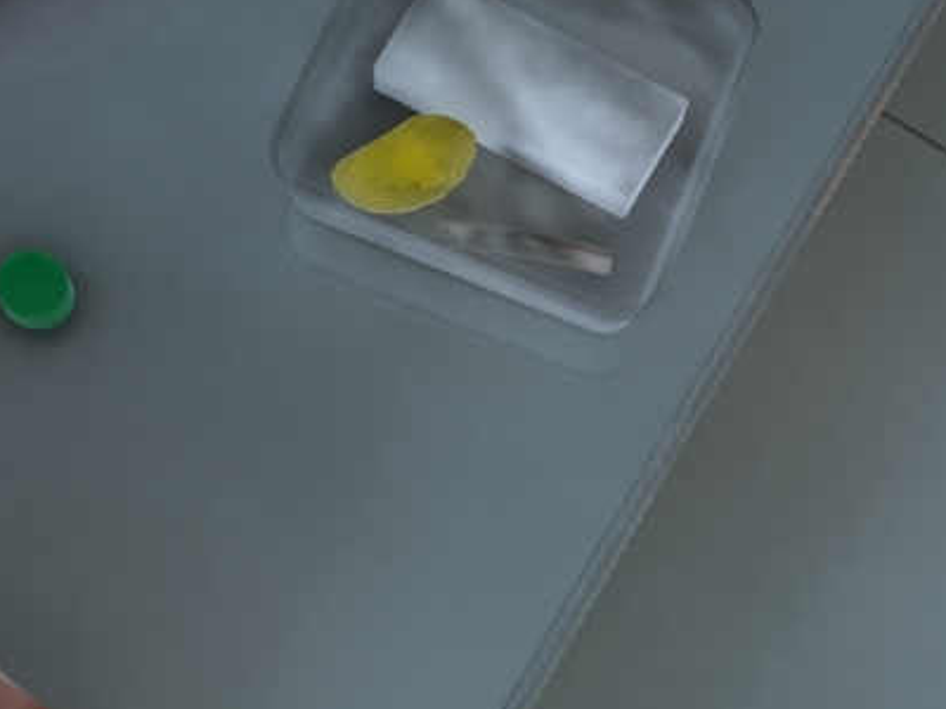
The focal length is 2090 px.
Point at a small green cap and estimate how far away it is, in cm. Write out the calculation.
Pixel: (29, 275)
Endpoints: (34, 251), (34, 327)
Apparent span = 327 − 251 = 76 px
Real span ≈ 2.3 cm
Depth = focal length × real span / apparent span = 2090 × 2.3 / 76 = 63.2 cm
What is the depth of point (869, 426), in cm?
107.5
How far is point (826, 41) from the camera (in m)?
0.68
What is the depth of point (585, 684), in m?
1.02
